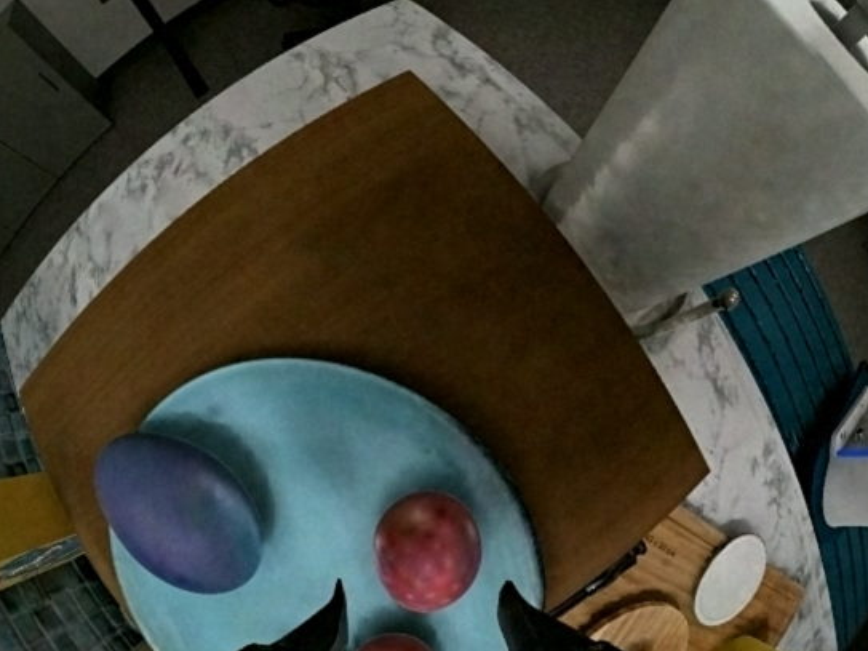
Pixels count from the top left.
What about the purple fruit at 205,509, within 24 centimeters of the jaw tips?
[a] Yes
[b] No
a

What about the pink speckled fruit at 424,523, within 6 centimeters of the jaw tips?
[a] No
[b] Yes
b

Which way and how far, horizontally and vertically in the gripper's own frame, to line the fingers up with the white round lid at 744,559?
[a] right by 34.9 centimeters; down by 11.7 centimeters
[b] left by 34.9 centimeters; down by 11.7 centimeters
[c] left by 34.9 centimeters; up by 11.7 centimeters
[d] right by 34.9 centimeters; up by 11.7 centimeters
a

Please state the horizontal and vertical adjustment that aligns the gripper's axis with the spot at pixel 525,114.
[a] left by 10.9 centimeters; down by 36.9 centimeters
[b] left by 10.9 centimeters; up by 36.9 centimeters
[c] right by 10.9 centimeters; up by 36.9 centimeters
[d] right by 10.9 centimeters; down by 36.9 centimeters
c

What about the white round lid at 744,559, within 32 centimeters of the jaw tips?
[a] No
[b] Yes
a

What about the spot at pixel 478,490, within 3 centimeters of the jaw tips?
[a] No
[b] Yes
a

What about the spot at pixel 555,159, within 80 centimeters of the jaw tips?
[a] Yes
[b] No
a

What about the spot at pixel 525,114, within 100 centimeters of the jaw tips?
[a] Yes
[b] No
a

